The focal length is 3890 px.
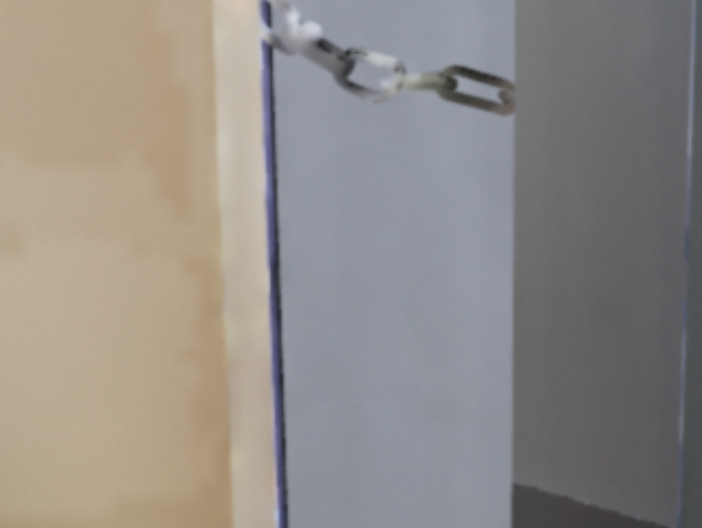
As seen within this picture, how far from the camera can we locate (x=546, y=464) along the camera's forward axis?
108.3cm

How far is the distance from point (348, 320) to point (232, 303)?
505 millimetres

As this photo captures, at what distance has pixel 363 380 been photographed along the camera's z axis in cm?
146.5

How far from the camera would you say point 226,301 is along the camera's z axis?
3.118ft

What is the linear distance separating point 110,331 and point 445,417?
47.8 centimetres

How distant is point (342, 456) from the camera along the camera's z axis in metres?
1.488

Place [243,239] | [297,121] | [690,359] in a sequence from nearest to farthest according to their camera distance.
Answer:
[243,239] → [690,359] → [297,121]

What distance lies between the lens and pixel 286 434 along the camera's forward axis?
1499 mm

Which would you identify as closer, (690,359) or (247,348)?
(247,348)

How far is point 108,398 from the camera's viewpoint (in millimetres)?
994

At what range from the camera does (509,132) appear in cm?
137.6

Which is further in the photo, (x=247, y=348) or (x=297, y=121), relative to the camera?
(x=297, y=121)

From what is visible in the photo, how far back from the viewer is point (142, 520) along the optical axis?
100.4 centimetres

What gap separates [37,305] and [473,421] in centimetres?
46.4

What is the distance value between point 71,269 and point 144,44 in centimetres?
7.8

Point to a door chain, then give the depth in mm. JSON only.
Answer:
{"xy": [295, 31], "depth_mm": 1134}

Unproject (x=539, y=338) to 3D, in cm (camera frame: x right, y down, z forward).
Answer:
(5.2, 2.0, 106.5)

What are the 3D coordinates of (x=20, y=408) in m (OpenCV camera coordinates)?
(-0.087, 0.038, 1.021)
